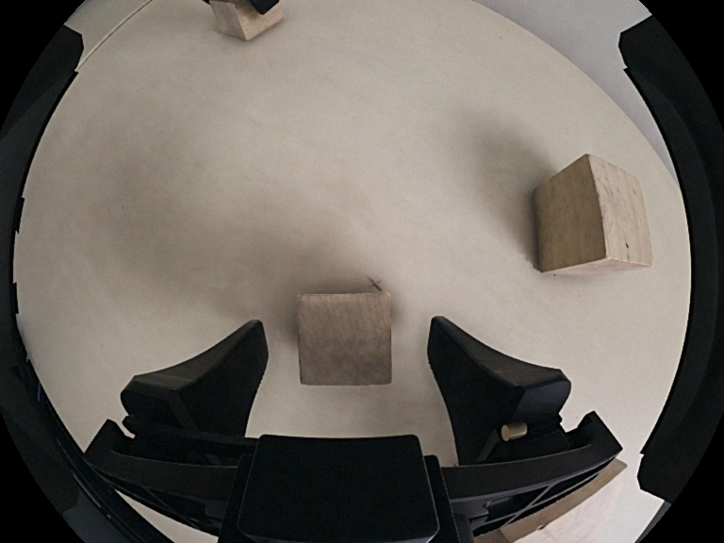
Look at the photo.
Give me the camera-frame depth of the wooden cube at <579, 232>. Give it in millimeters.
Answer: 113
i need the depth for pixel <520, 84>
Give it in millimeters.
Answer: 176
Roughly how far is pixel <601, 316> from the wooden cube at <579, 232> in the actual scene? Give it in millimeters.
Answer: 99
